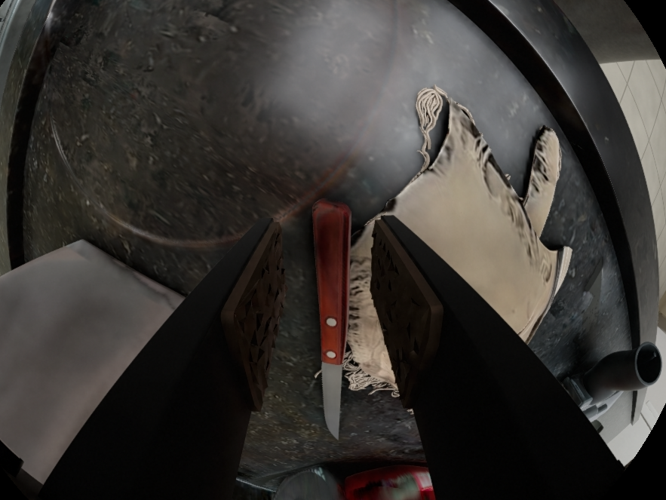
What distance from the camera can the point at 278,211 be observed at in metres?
0.124

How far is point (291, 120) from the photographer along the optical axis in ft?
0.348

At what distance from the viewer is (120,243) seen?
13.3 cm

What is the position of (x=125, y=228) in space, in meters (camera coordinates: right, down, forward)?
(-0.126, -0.011, 0.128)

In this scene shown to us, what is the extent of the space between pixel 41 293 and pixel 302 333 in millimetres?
153

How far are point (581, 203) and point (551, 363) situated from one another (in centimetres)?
15.4

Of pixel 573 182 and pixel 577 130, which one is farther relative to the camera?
pixel 573 182

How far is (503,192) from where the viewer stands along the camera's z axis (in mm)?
107

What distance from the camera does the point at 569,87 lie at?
2.90 inches

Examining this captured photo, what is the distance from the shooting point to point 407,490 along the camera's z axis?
193 mm

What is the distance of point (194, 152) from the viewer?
0.365ft

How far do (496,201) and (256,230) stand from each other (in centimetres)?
10.3

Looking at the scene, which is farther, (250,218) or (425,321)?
(250,218)

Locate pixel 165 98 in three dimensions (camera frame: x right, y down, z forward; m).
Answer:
(-0.082, -0.074, 0.099)

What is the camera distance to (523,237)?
0.346 ft

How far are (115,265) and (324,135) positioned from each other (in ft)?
0.485

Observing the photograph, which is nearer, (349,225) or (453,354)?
(453,354)
